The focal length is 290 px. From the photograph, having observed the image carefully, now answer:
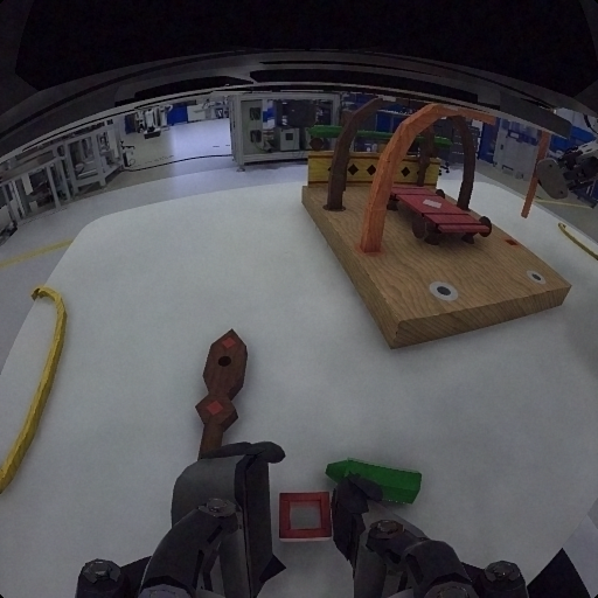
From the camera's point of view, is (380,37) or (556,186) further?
(556,186)

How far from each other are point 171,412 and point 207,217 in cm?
29.8

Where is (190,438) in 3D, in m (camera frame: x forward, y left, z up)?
(0.141, 0.060, -0.078)

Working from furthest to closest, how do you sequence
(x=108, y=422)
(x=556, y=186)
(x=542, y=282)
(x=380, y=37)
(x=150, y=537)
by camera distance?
1. (x=556, y=186)
2. (x=542, y=282)
3. (x=108, y=422)
4. (x=150, y=537)
5. (x=380, y=37)

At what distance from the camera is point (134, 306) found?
23.0 cm

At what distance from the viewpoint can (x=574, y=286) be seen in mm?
264

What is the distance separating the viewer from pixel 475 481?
115mm

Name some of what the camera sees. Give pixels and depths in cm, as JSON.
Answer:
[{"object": "red hollow block", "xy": [300, 501], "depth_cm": 9.6}, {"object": "dark arch", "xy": [345, 144], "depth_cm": 27.9}, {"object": "curved rod", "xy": [50, 373], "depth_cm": 15.7}, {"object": "post", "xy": [230, 353], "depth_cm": 17.9}, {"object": "curved orange beam", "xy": [388, 155], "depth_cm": 19.5}]

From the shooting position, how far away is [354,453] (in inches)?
5.37

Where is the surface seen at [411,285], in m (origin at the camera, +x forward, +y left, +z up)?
(0.207, -0.085, 0.010)

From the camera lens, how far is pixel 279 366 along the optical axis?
0.18 m

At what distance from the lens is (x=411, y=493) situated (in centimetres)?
10.5

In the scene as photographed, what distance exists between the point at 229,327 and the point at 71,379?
0.433 ft

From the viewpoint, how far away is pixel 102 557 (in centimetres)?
7.7

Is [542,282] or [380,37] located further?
[542,282]

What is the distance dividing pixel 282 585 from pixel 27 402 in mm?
210

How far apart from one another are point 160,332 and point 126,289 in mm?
84

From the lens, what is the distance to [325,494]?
0.10 m
